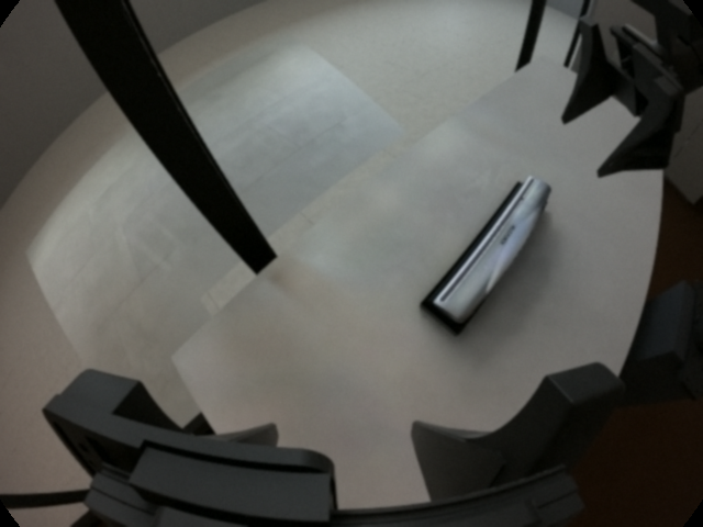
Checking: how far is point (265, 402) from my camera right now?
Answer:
29.6 cm
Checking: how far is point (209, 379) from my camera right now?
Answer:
31.2 cm
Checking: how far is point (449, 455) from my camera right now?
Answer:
8.8 cm
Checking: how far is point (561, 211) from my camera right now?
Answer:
36.8 cm
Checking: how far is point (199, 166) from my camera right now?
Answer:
31.9 cm
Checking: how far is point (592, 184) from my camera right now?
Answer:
38.6 cm
